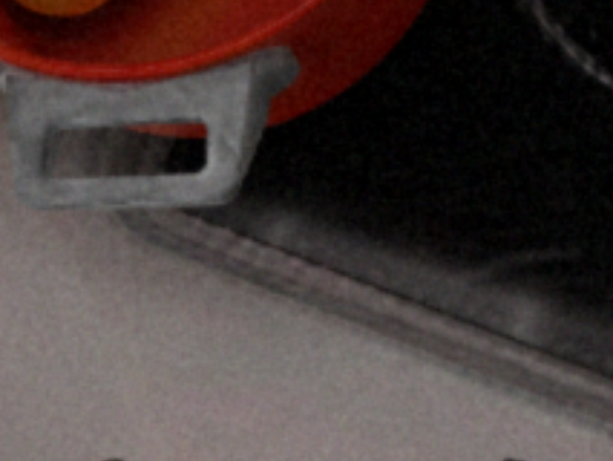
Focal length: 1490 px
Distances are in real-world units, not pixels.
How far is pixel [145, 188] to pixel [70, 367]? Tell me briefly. 0.058 m or so.
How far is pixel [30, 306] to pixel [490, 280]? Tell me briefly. 0.073 m or so.
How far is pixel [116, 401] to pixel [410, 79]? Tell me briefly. 0.069 m or so.
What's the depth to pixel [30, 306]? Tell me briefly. The camera is 0.239 m from pixel [30, 306].
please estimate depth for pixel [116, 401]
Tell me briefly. It's roughly 0.236 m from the lens.
